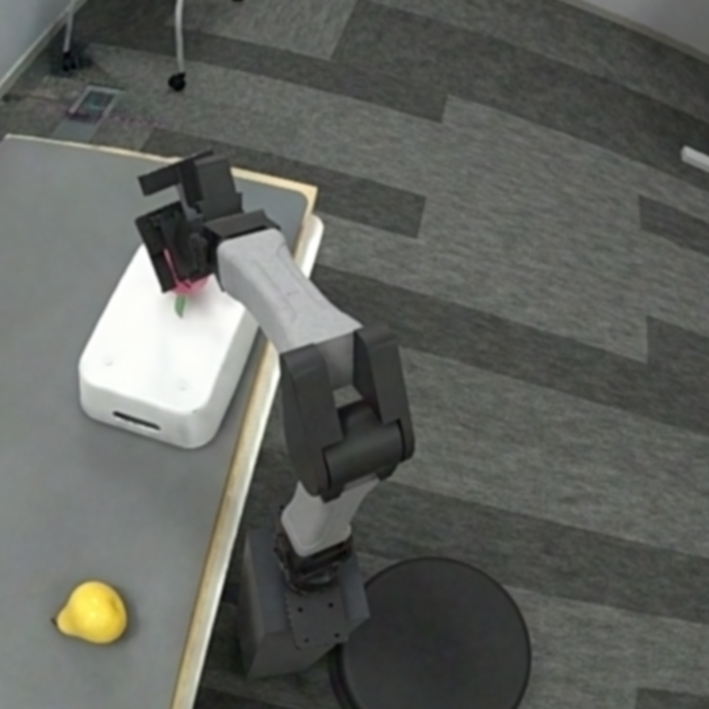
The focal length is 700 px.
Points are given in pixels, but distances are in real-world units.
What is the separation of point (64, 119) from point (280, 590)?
6.745 feet

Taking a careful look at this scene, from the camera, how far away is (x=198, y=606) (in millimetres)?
841

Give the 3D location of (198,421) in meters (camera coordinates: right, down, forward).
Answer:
(-0.204, 0.086, 0.901)

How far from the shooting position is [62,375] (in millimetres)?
967

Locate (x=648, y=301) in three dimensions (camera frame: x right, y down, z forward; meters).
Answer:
(1.039, -0.201, 2.347)

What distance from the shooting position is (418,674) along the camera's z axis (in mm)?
1372

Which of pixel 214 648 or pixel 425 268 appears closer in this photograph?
pixel 214 648

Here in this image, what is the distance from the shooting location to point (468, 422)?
195.7 cm

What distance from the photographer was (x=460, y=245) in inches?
90.41

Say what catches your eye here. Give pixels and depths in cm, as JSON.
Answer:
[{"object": "yellow pear", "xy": [92, 613], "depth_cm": 74.3}]

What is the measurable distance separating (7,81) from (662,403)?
8.525 feet

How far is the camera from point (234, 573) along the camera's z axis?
162.6 cm

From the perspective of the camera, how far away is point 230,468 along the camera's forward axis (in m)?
0.946

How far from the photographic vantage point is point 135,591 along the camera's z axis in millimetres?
833

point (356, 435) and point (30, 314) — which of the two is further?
point (30, 314)

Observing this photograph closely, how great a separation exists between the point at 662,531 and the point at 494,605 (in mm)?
724

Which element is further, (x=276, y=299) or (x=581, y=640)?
(x=581, y=640)

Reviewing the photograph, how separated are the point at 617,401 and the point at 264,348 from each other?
56.05 inches
